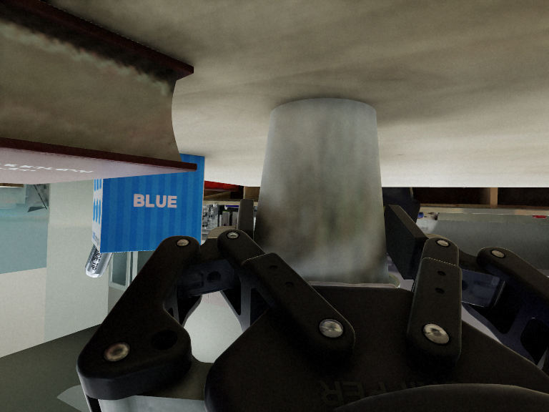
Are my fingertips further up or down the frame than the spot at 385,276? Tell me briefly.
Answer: In the frame, the fingertips appear further up.
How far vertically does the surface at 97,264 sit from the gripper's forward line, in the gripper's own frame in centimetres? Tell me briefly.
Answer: Approximately 11.7cm down.
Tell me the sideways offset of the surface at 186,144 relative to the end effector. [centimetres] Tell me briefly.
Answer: For the surface at 186,144: 9.4cm to the left.
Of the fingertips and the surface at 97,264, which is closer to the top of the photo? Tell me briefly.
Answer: The fingertips are nearer the top of the photo than the surface at 97,264.
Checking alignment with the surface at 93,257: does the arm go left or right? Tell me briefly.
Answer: Should be left.
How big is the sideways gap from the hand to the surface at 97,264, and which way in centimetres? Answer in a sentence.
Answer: That's 20.8cm to the left.
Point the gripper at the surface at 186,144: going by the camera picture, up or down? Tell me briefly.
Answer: Up, toward the surface at 186,144.
